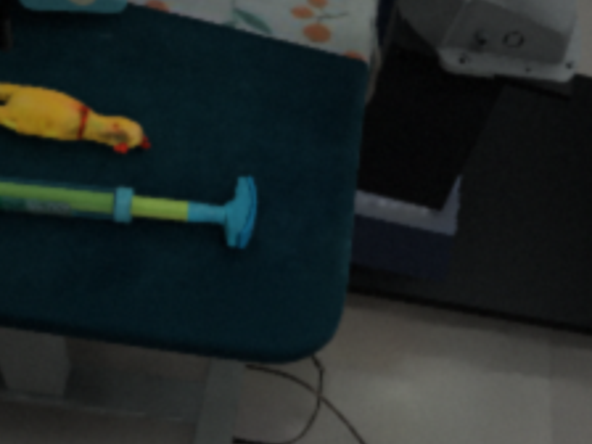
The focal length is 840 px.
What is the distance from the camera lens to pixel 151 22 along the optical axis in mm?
906

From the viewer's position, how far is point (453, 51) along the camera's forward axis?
93.0 centimetres

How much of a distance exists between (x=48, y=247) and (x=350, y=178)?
0.28 meters

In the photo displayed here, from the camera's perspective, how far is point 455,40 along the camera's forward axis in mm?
922

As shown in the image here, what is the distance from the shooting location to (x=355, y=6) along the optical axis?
0.96 metres

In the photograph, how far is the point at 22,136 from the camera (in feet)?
2.65

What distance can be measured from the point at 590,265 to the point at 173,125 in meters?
0.94

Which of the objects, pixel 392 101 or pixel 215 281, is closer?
pixel 215 281

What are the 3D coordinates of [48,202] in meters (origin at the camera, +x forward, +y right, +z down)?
(0.744, -0.202, -0.016)

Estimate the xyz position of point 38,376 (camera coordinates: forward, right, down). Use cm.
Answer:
(128.8, -36.9, 22.6)

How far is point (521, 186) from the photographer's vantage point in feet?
5.17

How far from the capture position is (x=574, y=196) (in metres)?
1.58

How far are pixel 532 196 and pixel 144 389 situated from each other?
77.8 cm

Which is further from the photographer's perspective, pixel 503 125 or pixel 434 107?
pixel 503 125

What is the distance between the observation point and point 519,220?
1.53m

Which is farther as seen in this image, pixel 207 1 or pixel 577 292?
pixel 577 292

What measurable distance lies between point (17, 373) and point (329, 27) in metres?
0.71

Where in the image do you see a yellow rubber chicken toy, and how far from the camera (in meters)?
(62, 112), 0.782 meters
